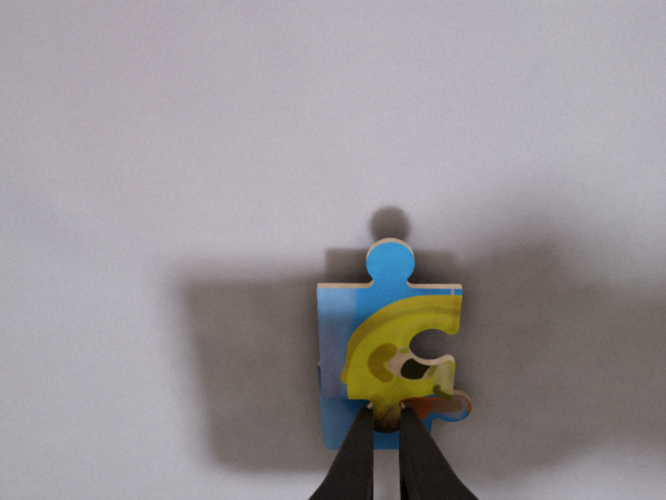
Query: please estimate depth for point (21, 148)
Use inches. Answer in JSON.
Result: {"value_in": 4.6}
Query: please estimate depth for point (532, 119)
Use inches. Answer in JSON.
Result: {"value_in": 4.2}
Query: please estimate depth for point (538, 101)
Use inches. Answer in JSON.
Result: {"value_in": 4.2}
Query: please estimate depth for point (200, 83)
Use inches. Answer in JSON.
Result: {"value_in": 4.3}
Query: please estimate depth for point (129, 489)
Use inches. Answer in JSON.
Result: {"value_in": 6.5}
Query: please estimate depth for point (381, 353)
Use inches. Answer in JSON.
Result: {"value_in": 4.5}
